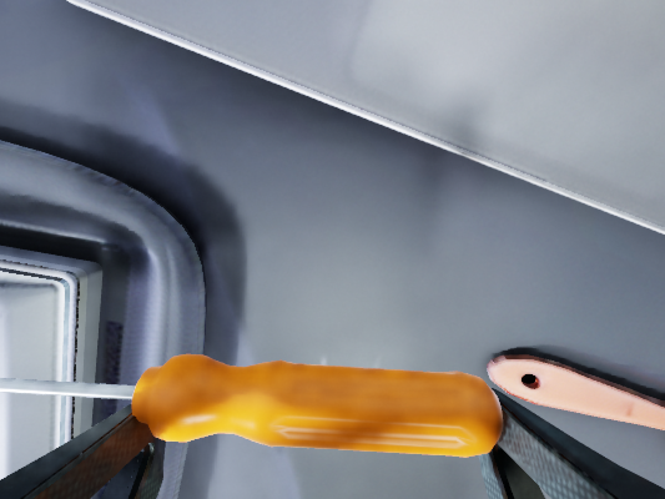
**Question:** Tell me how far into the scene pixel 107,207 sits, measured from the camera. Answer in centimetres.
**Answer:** 13.2 cm

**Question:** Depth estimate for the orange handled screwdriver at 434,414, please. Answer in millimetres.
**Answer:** 76 mm

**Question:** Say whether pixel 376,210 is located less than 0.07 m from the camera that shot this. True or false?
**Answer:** false

